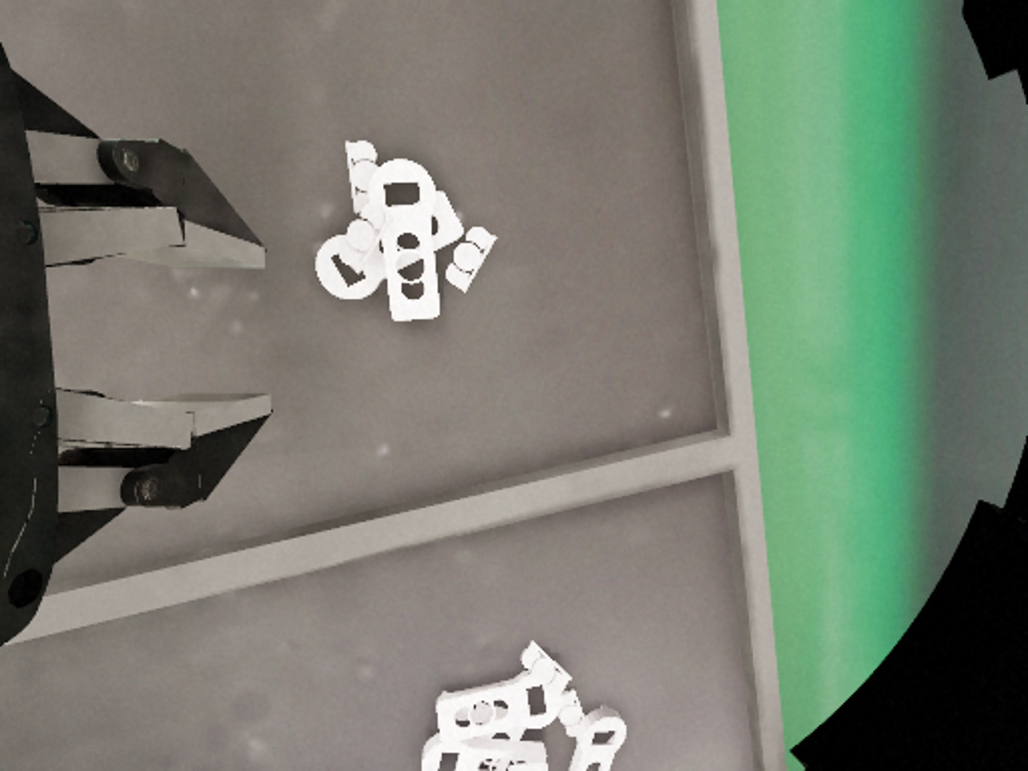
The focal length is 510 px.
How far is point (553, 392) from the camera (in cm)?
22.2
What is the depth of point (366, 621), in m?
0.229
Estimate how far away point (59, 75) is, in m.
0.176
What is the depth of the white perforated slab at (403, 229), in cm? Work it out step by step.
True span ~ 5.7 cm
Edge pixels: (401, 161), (407, 319)
Span in the image = sqrt((407 - 401)**2 + (319 - 161)**2) = 158 px
Depth = focal length * true span / span in the image = 510 * 5.7 / 158 = 18.4 cm
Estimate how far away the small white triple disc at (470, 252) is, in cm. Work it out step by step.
True span ~ 2.5 cm
Edge pixels: (452, 284), (483, 230)
Span in the image = sqrt((483 - 452)**2 + (284 - 230)**2) = 62 px
Depth = focal length * true span / span in the image = 510 * 2.5 / 62 = 20.6 cm
